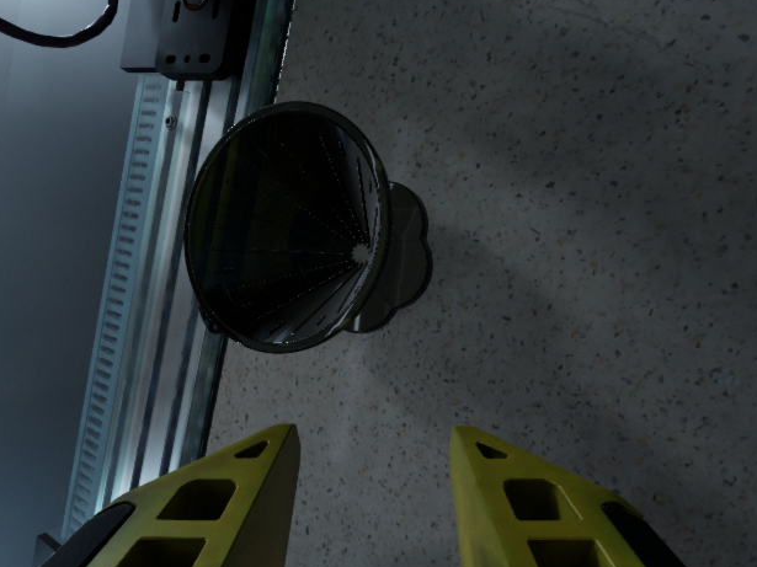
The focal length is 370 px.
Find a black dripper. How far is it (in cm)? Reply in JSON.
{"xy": [241, 235], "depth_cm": 19.1}
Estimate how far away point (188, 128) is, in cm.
29.6
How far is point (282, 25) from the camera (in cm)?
28.7
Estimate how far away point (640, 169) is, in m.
0.179
